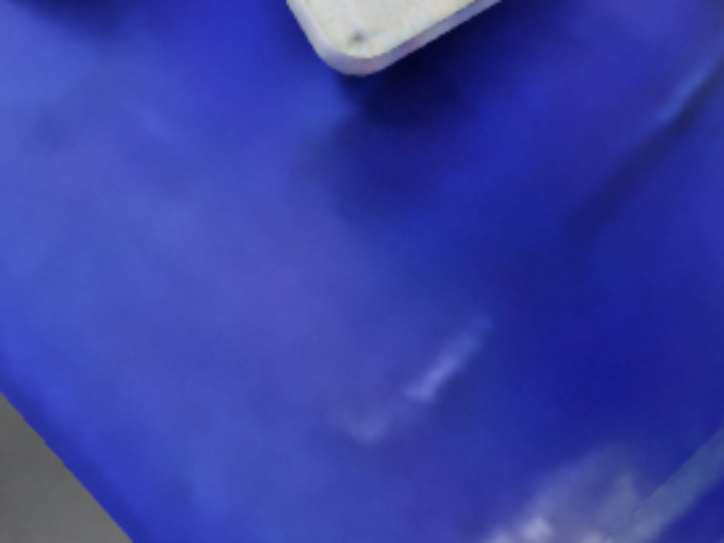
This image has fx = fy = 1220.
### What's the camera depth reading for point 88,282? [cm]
37.1 cm

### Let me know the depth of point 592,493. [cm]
38.4 cm

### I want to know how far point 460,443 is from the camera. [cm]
38.1 cm

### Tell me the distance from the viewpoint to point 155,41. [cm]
37.2 cm

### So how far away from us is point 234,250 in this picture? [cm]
37.4 cm

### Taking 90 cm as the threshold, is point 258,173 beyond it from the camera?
Nope

